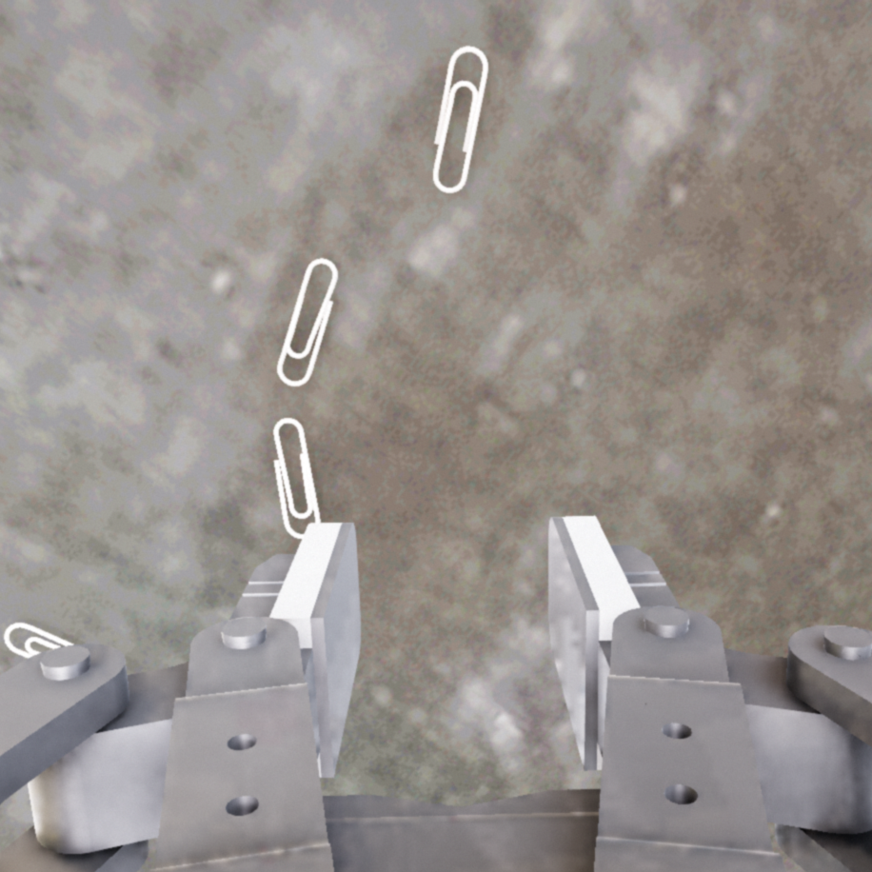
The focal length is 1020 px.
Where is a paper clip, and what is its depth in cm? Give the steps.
Position in the image: (307, 478)
Endpoints: (283, 418), (301, 518)
Span in pixels = √((301 - 283)² + (518 - 418)²) = 102 px
Real span ≈ 2.4 cm
Distance = focal length × real span / span in pixels = 1020 × 2.4 / 102 = 24.0 cm
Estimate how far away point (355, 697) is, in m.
0.253
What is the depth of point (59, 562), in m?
0.243
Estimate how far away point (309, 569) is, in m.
0.137
